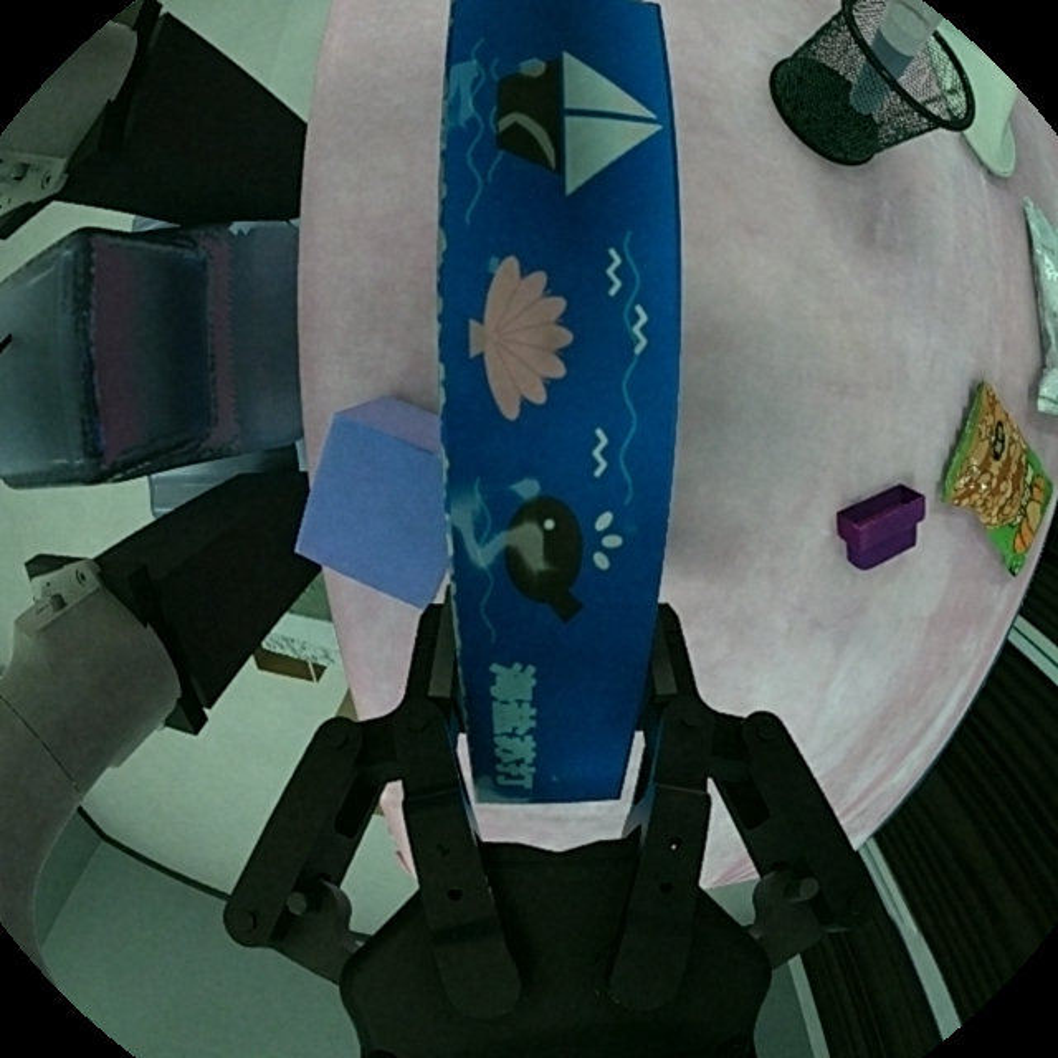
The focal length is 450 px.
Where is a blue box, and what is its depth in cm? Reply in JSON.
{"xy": [538, 75], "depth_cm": 5.4}
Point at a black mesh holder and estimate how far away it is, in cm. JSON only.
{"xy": [805, 126], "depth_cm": 15.2}
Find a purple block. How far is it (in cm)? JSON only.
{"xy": [880, 521], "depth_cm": 22.7}
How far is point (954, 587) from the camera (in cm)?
28.0
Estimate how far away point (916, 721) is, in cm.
34.3
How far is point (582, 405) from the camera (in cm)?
7.9
